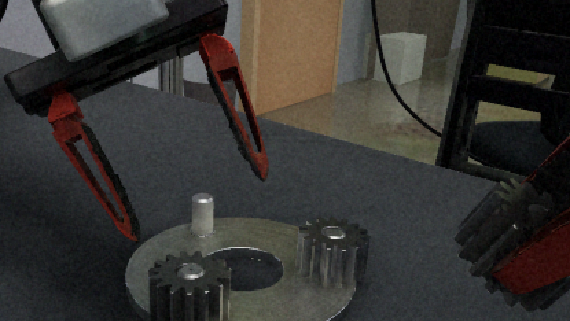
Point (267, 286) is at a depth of 36 cm.
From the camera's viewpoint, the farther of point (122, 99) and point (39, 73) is point (122, 99).
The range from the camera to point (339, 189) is 51 cm.
